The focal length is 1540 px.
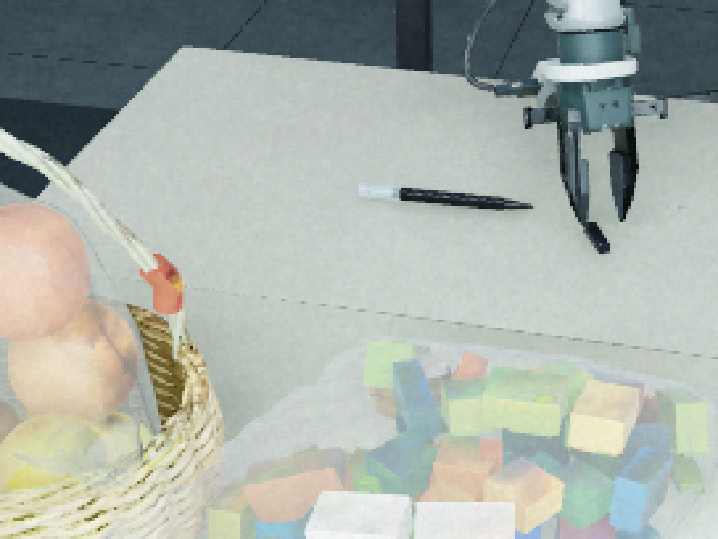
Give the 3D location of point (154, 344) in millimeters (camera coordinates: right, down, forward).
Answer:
(-118, 44, 914)

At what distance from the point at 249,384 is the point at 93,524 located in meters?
0.24

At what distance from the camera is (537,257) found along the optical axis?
3.753ft

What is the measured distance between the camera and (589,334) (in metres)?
1.05

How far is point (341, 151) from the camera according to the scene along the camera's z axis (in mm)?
1297

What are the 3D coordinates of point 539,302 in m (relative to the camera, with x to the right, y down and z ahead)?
(0.129, 0.024, 1.092)

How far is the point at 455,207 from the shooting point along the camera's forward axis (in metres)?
1.21

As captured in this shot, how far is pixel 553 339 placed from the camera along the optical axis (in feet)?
3.45

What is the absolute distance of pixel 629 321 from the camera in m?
1.07

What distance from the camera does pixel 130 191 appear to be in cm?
124.9

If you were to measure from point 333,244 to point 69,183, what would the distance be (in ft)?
1.30

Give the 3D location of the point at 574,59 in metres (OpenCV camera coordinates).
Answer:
(0.155, -0.151, 1.103)

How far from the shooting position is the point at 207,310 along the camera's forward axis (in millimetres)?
1098

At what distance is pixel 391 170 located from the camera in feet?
4.16
